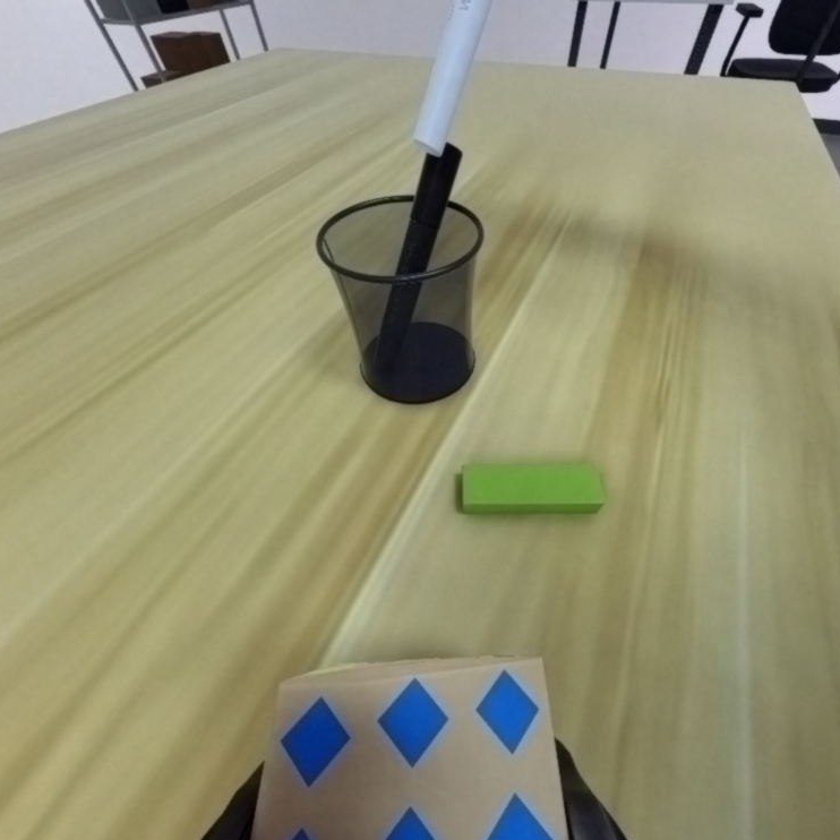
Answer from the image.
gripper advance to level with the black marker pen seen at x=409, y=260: 5 inches
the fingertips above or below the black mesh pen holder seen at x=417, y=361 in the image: below
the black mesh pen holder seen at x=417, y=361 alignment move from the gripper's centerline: 1 inch left and 4 inches up
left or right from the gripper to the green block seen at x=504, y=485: right
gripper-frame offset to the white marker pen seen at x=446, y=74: 0 inches right, 9 inches up and 3 inches forward
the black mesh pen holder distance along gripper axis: 5 inches
